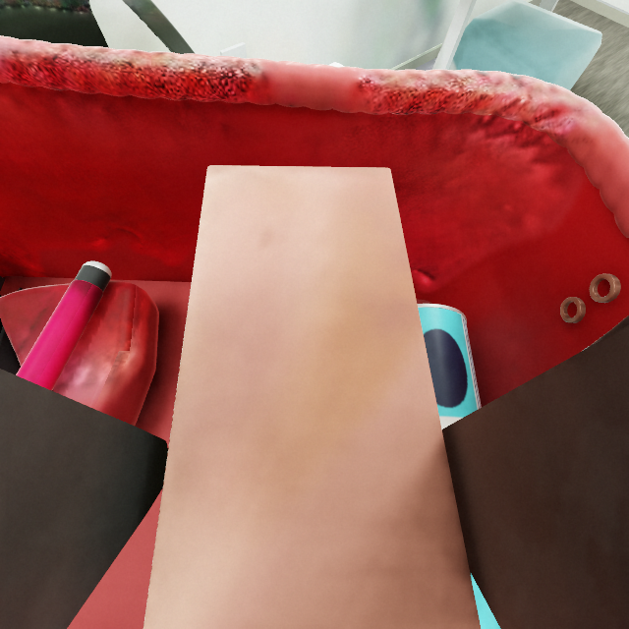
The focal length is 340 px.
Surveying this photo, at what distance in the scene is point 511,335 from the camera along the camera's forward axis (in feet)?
0.61

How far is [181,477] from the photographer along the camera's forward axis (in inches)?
2.83

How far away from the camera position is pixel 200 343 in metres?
0.09

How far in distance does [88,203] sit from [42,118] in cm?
5.1

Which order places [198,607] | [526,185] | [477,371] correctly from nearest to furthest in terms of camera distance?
[198,607], [526,185], [477,371]

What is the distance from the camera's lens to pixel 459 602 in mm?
65

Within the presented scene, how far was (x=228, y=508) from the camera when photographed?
0.07 metres

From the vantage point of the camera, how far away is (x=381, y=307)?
3.64 inches

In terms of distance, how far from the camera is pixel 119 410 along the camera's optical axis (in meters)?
0.19

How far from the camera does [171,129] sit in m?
0.15

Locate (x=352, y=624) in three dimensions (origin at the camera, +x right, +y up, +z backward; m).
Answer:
(0.007, -0.057, -0.063)

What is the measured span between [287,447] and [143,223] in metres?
0.19

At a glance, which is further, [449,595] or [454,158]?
[454,158]

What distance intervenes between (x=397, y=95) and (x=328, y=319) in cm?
10.5

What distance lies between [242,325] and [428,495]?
0.06m

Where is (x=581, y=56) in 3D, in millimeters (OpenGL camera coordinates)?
(974, 942, -1236)

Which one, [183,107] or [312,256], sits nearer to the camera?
[312,256]
